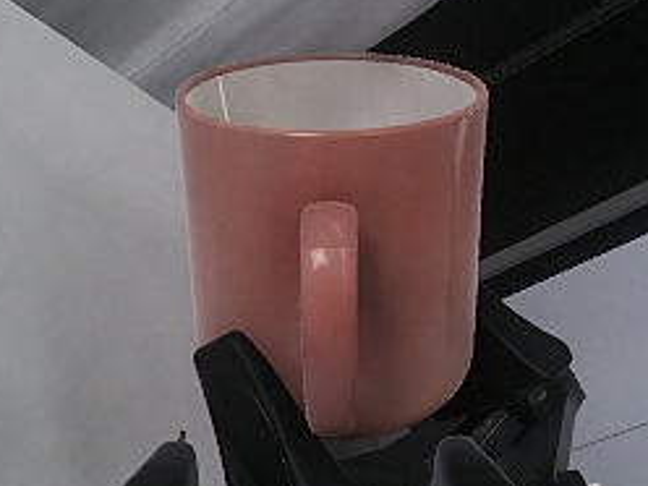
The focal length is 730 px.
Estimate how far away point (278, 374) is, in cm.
18.6
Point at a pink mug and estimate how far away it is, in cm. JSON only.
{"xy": [283, 244], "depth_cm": 16.9}
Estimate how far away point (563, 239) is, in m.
1.81
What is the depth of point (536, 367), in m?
0.24
